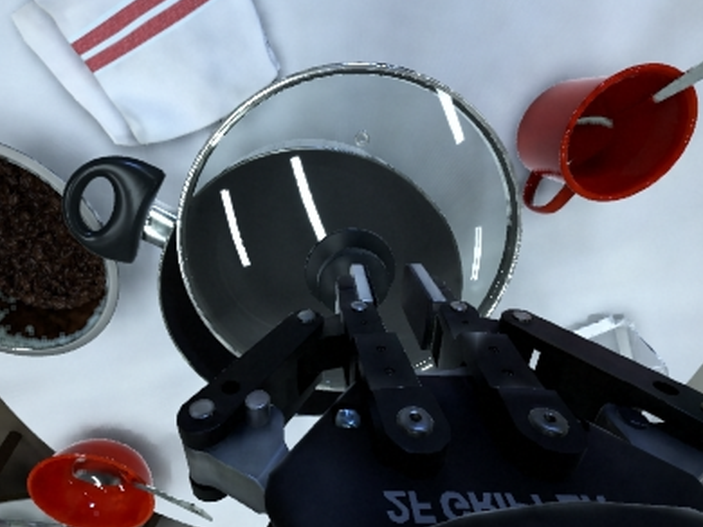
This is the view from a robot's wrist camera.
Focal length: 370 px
> fingers -> the red mug at pixel (644, 148): lateral, vertical, depth (centimetres)? Reply in plain English.
Move 23.0 cm to the right, 4.0 cm up and 16.3 cm forward.
> What movement along the gripper's own three axes takes its tips to the point at (660, 116) (centimetres)? Reply in plain English.
23.0 cm to the right, 6.4 cm up and 15.9 cm forward in the hand's frame.
> From where the fingers are now, what move reaches the point at (631, 96)? Give all three directions. Report lengths in centimetres. Reply in plain English.
22.1 cm to the right, 7.7 cm up and 18.3 cm forward in the hand's frame.
